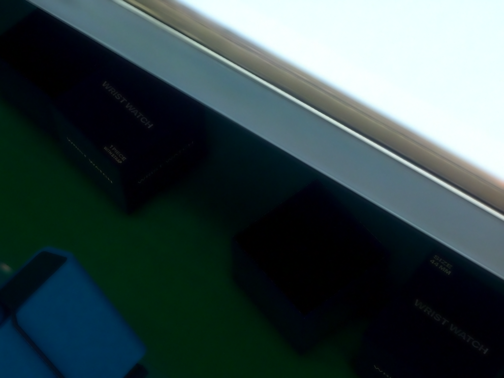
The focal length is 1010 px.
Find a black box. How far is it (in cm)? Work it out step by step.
Position in the image: (132, 163)
Edges: (92, 73), (173, 181)
Size in the image = √((173 - 92)² + (181 - 73)²) = 135 px
Real size ≈ 11.5 cm
Distance from the camera = focal length × real size / size in the image = 1010 × 11.5 / 135 = 86.0 cm
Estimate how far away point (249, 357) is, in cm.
80.1
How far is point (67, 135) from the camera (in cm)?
86.2
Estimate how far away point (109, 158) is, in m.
0.814
